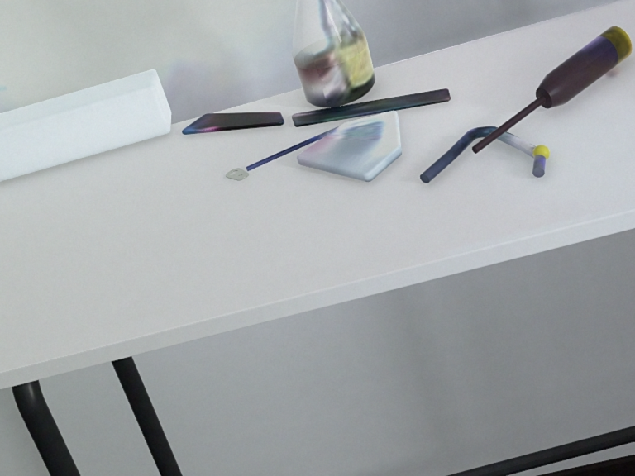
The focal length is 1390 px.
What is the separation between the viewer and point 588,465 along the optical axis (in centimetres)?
175.3

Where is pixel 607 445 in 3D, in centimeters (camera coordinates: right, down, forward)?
(32.3, 23.2, 154.5)

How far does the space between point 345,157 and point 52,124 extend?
317 millimetres

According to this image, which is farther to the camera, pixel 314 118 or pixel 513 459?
pixel 513 459

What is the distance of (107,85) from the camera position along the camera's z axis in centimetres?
135.1

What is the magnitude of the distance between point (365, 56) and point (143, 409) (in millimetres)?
458

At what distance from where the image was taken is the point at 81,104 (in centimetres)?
132.7

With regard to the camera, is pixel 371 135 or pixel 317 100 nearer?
pixel 371 135

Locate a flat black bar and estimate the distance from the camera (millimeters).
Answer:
(241, 122), 1309 millimeters

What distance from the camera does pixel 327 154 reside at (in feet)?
3.914

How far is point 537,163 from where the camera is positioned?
1081 millimetres

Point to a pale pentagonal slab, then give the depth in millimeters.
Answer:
(366,137), 1199 millimeters

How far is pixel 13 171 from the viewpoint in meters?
1.348

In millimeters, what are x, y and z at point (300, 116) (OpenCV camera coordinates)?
(-16, -112, 1287)

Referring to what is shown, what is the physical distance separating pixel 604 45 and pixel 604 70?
2.1cm

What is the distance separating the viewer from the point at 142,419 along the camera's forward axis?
1477mm

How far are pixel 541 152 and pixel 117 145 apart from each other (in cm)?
44.9

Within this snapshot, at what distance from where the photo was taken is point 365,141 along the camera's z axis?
1.193 m

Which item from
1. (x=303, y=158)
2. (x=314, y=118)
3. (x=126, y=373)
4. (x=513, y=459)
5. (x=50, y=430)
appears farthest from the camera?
(x=513, y=459)

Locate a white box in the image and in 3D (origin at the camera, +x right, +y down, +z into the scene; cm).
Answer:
(79, 130), at (-22.8, -10.3, 133.3)

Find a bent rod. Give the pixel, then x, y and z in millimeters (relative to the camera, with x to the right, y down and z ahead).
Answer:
(466, 142), at (123, -79, 1145)
